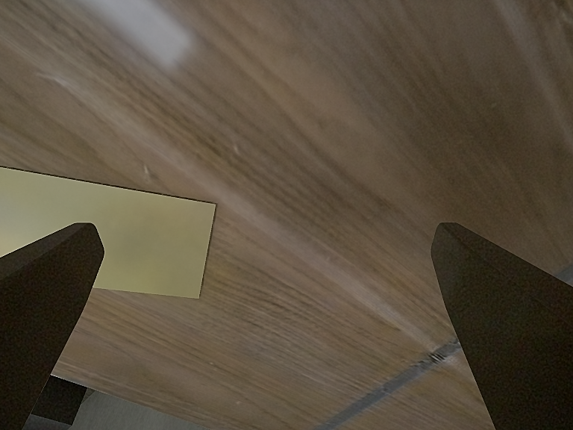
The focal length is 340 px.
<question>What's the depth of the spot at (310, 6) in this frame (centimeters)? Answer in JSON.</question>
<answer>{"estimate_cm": 16.1}</answer>
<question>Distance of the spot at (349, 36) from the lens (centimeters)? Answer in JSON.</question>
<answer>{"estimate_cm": 16.9}</answer>
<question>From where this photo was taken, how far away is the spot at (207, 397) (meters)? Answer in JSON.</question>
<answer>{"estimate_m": 0.317}</answer>
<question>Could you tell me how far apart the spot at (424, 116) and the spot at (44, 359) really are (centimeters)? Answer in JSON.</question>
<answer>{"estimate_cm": 19.8}</answer>
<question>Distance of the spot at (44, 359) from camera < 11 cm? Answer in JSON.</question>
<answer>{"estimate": true}</answer>
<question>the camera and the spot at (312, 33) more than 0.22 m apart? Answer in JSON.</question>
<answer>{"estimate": false}</answer>
